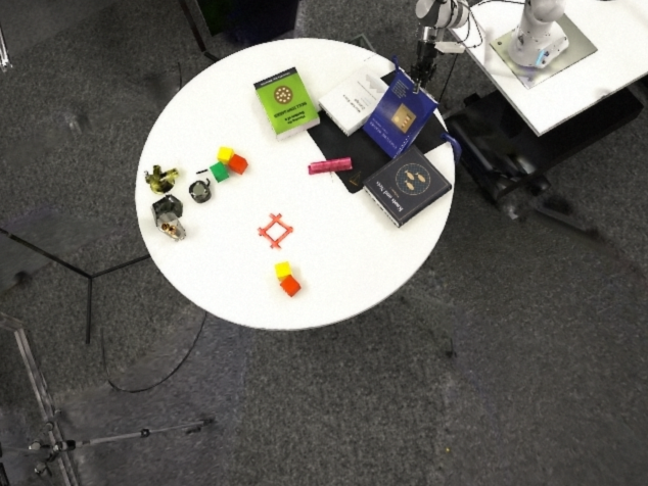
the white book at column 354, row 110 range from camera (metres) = 2.4
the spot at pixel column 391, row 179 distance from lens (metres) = 2.3
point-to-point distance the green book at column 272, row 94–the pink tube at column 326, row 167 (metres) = 0.4
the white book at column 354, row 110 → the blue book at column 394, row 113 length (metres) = 0.2
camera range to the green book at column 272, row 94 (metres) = 2.5
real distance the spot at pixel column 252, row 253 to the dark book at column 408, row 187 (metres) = 0.6
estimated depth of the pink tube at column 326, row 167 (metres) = 2.4
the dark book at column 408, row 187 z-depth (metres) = 2.3
